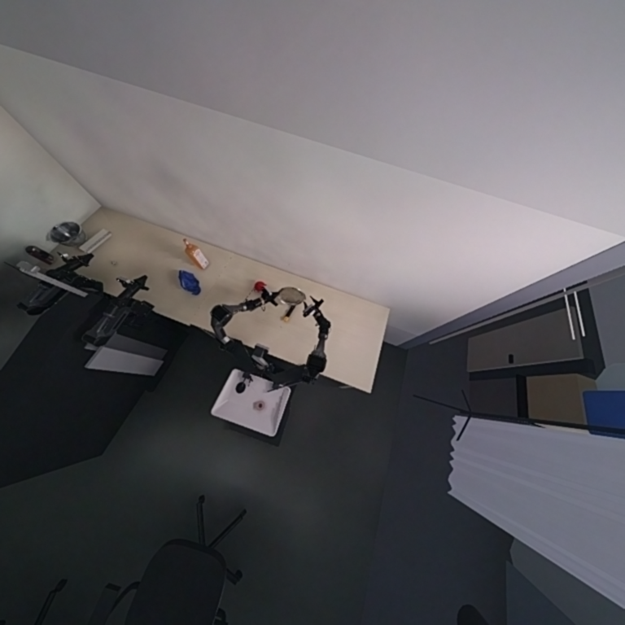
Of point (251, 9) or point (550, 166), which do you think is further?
point (550, 166)

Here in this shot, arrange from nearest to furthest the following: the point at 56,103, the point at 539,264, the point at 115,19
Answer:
the point at 115,19, the point at 539,264, the point at 56,103

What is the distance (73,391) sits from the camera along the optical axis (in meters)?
1.332

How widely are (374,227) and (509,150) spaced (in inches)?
19.62

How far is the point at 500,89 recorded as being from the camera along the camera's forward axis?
517 mm

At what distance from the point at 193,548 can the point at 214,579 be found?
0.205 meters

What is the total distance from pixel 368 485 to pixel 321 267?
6.505 ft

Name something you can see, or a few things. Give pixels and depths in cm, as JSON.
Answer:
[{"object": "silver metal plate", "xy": [295, 295], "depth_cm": 146.0}, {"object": "steel bowl", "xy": [78, 235], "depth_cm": 157.0}]

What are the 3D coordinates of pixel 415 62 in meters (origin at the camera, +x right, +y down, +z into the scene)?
(0.272, -0.662, 0.526)

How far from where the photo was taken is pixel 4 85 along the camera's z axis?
1.035m

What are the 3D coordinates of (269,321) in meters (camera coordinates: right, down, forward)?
(-0.329, 0.066, 1.532)

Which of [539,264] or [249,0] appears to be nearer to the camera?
[249,0]

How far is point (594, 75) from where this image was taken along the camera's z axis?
45.6 cm

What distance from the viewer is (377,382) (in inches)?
84.63

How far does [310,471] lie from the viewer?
1.813 metres

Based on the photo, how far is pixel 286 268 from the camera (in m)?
1.666

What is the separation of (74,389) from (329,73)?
2.182 meters

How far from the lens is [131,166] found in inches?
48.67
